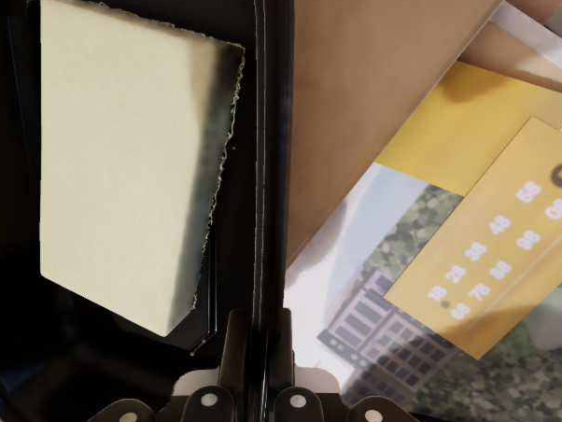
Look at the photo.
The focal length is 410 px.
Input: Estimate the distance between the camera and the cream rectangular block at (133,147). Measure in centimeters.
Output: about 13.8 cm
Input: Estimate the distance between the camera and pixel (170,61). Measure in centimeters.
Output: about 12.3 cm
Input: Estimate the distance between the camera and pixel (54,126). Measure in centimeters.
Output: about 14.6 cm
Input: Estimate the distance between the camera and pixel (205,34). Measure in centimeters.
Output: about 14.2 cm
